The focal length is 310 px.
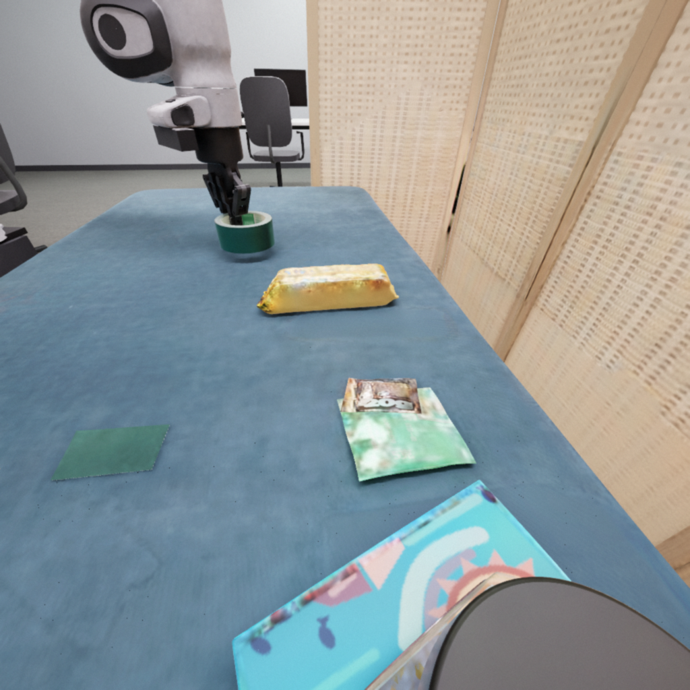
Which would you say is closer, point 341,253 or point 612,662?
point 612,662

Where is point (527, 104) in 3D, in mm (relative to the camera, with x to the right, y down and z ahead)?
(419, -552, 721)

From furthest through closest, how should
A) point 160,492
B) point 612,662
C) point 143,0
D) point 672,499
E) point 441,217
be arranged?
point 441,217 → point 672,499 → point 143,0 → point 160,492 → point 612,662

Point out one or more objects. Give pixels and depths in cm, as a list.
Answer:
- small brown snack packet (403,391): 31.7 cm
- green rectangle (92,451): 26.6 cm
- green packet (371,449): 26.3 cm
- golden snack package (294,293): 41.5 cm
- green tape roll (254,228): 53.4 cm

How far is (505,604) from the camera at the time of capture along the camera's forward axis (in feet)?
0.232

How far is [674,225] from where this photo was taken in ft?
1.465

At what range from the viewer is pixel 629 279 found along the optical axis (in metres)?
0.513

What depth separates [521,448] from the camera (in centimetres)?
27.5

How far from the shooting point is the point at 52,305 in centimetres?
44.8

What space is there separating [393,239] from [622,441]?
1.810ft

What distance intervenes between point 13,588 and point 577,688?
0.293 m

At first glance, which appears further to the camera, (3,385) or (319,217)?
(319,217)

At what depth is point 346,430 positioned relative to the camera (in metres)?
0.282

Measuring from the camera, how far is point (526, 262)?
0.747 metres

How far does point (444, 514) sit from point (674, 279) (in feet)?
1.736

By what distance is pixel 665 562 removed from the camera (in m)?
0.208

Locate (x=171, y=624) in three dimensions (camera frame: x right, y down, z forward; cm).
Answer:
(-10.0, 16.0, 18.1)

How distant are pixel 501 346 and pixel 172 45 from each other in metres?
0.869
